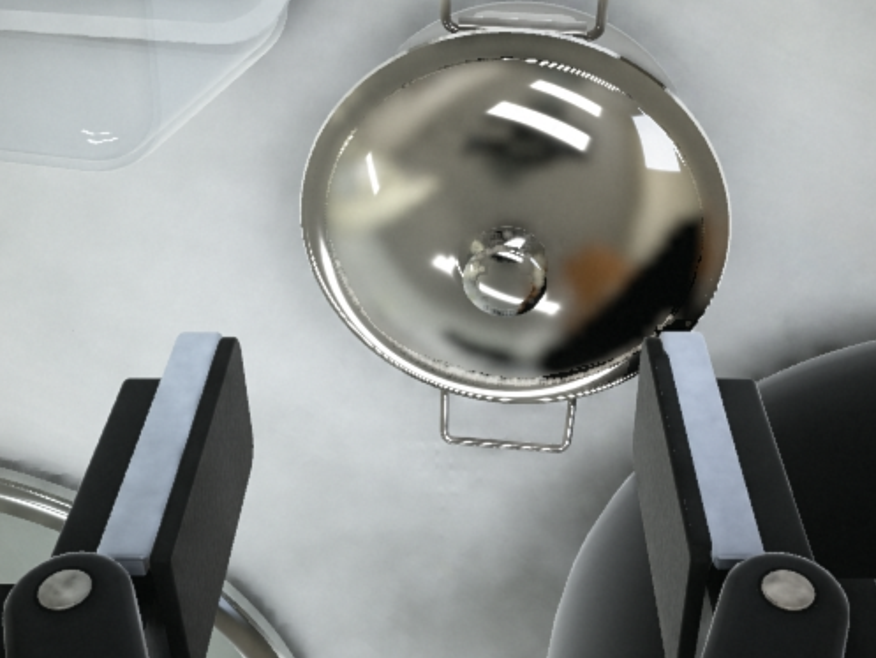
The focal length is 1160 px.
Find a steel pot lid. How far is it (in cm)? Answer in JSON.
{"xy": [497, 265], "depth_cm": 24.1}
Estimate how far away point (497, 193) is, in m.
0.244
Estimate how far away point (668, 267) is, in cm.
25.5
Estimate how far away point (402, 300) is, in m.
0.263
